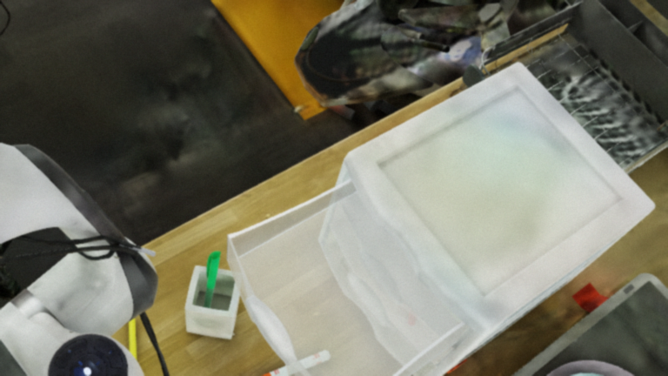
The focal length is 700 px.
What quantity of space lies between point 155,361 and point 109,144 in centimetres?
116.5

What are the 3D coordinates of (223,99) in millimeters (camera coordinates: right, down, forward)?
(-342, -275, 2176)

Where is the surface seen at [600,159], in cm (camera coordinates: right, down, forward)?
(35.1, -3.7, 92.1)

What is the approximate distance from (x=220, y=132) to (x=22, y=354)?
149.3cm

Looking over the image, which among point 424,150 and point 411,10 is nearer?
point 424,150

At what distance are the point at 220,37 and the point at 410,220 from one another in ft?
5.336

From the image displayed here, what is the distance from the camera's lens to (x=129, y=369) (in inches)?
25.40

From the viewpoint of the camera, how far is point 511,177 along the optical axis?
89.1cm

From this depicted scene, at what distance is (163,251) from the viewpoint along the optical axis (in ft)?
3.574

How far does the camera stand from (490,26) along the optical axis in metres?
1.871

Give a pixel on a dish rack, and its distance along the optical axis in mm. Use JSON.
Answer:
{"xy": [532, 35], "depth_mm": 1334}

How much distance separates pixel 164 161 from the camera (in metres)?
2.035

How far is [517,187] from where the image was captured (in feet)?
2.905

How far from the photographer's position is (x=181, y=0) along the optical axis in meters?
2.351

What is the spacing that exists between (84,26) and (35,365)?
1.803 m

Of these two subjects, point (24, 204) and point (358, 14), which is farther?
point (358, 14)

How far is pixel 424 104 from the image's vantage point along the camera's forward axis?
4.319 ft

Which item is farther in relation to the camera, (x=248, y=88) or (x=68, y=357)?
(x=248, y=88)
